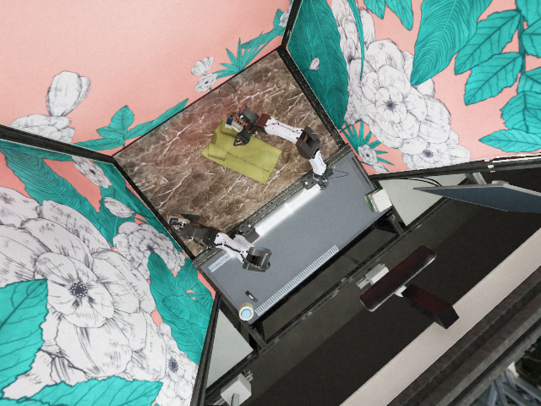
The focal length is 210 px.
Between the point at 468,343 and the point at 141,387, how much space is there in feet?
2.251

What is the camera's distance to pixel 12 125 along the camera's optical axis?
2.063ft

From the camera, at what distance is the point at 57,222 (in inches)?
23.28

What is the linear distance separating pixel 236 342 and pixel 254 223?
0.779m

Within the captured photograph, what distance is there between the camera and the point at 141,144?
1145mm

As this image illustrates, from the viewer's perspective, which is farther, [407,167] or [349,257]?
[349,257]

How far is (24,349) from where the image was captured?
366mm

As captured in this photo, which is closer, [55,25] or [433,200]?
[55,25]

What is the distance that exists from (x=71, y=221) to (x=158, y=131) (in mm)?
686

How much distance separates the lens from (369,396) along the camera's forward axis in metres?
0.355

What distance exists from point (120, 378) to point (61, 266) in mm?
307

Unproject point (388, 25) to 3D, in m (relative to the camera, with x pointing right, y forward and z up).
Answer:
(0.406, 0.714, 0.610)

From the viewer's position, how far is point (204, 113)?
46.72 inches

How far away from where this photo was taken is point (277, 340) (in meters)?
1.324

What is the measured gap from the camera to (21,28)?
45.1 cm

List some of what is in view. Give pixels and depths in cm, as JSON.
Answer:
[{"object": "white rectangular block", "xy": [379, 200], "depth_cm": 129.7}]

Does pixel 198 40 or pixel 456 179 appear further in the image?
pixel 456 179

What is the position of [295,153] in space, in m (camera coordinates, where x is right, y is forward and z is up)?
(0.154, 1.279, 0.305)
